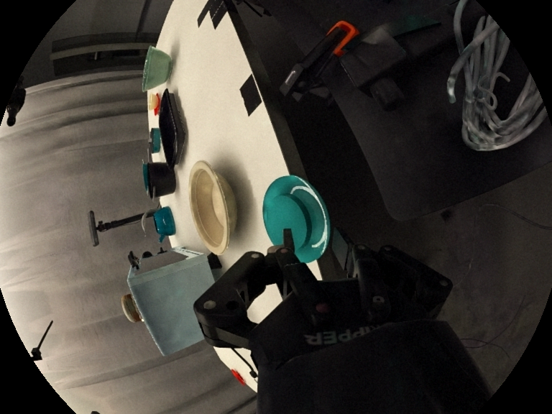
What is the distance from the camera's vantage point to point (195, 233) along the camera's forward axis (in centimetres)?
50.8

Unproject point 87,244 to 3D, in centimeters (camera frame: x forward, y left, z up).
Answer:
(73.4, 105.2, -21.0)

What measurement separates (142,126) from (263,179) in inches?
50.94

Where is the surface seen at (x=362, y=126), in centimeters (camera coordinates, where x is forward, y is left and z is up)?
(17.7, -8.8, 8.1)

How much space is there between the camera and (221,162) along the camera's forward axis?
1.027 ft

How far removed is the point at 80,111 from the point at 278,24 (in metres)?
1.502

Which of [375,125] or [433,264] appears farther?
[433,264]

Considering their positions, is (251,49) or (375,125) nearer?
(375,125)

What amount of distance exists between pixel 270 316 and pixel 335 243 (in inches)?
4.12

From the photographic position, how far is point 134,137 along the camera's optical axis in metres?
0.998

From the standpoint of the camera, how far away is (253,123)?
23.4 centimetres

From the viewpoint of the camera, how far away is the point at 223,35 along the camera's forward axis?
245 millimetres

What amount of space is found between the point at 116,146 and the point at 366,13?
136.8 cm

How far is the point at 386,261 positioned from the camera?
0.113m

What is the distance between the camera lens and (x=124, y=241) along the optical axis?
35.00 inches

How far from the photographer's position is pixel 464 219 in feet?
1.820

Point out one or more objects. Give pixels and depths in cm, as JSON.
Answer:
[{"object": "light blue oven", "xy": [152, 282], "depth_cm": 30.1}, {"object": "black baking tray", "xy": [172, 127], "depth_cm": 51.3}, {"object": "green bowl", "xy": [153, 72], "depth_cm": 42.2}, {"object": "beige bowl", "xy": [203, 197], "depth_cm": 36.3}, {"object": "teal kettle", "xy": [166, 228], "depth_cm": 67.6}, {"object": "black saucepan", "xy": [157, 175], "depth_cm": 50.7}]

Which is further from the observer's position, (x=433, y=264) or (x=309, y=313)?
(x=433, y=264)
